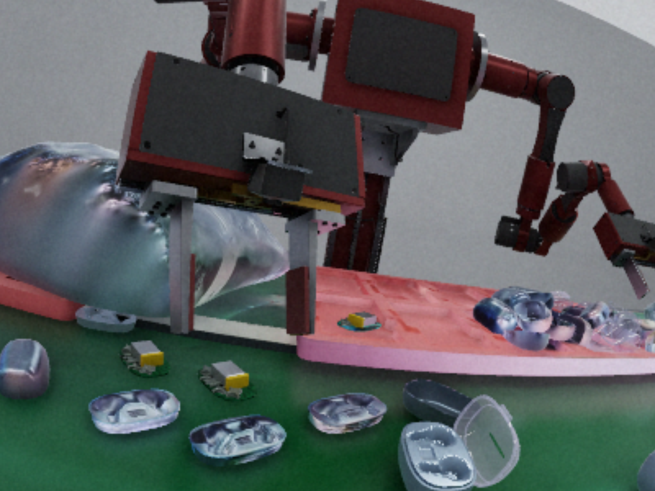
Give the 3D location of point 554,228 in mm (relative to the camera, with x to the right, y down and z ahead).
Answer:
(521, -36, 884)

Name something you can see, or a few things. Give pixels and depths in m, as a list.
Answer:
- open earbud case (438,460): 0.214 m
- circuit board (146,367): 0.298 m

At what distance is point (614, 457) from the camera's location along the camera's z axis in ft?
0.833

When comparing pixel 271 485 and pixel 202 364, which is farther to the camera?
pixel 202 364

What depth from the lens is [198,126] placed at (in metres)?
0.227

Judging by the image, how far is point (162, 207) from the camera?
232mm

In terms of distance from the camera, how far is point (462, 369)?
1.195ft

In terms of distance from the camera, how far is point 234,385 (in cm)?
30.2

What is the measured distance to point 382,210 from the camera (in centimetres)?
113.1

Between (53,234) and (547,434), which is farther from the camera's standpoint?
(53,234)

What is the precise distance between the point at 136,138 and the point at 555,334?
456mm

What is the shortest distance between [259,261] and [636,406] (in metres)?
0.450

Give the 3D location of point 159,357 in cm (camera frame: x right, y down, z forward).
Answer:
(-13.2, 8.9, 31.1)

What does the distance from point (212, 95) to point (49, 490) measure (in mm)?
239

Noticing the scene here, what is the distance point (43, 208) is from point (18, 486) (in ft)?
0.925

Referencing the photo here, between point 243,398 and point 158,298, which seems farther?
point 158,298

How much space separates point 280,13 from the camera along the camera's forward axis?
0.283 metres

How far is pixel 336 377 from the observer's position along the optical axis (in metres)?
0.357
